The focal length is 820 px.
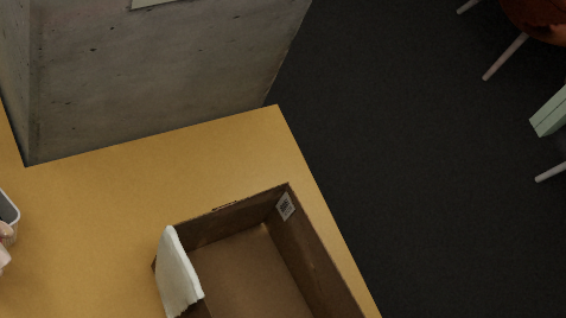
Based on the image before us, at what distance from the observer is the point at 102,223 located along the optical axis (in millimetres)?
2231

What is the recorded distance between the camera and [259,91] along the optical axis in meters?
2.47

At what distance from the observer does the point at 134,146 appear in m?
2.37

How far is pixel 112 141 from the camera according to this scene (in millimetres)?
2338

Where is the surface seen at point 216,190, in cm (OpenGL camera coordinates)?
(-19.5, -9.2, -238.1)

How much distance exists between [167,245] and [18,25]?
2.072 feet

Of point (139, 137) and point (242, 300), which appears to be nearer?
point (242, 300)

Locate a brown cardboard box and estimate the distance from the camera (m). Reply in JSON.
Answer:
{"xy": [248, 280], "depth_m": 2.267}

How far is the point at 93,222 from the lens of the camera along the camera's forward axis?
2.22 metres

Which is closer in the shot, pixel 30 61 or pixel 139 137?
pixel 30 61

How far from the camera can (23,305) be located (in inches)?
81.21

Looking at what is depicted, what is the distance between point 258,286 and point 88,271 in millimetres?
468

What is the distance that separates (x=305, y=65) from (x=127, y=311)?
1806mm

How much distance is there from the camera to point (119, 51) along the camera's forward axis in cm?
194.3

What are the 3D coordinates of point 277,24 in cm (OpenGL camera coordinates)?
(-1.6, 35.6, -216.0)

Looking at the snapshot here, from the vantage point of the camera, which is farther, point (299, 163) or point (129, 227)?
point (299, 163)

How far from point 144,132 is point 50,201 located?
13.48 inches

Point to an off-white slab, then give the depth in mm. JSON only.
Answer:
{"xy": [177, 290], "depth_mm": 2020}

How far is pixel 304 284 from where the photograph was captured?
2.26 m
